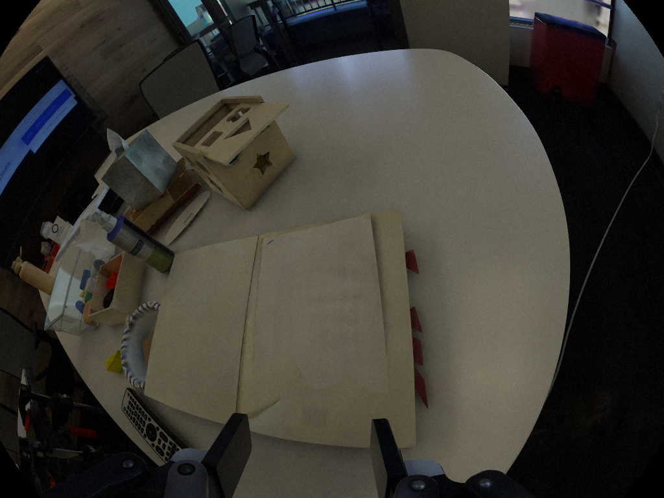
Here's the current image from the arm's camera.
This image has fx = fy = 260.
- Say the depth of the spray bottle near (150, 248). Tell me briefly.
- It's 39.1 cm away.
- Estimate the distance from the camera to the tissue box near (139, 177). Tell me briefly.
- Roughly 43.8 cm from the viewpoint.
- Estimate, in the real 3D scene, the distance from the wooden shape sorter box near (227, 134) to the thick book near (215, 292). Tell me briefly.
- Approximately 22.7 cm.
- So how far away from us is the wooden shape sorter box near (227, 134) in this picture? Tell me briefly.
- About 34.2 cm.
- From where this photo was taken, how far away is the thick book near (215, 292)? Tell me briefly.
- Somewhere near 32.0 cm.
